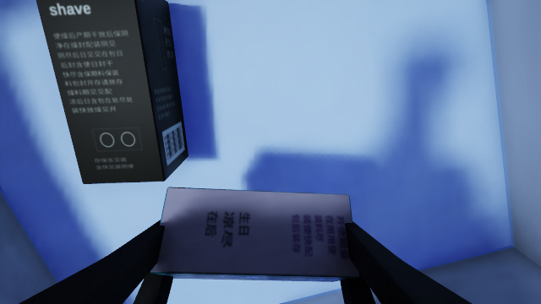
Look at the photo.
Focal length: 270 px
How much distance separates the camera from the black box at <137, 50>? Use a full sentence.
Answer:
The black box at <137, 50> lies at roughly 11.0 cm from the camera.
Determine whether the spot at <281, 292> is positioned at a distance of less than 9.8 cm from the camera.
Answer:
no
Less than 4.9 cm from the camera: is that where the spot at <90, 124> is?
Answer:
no
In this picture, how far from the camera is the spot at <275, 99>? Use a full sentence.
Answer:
The camera sees the spot at <275, 99> at a depth of 15.5 cm.
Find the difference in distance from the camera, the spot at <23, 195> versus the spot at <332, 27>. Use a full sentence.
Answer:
Behind the spot at <332, 27>, at a greater camera distance, sits the spot at <23, 195>, by 2.8 cm.
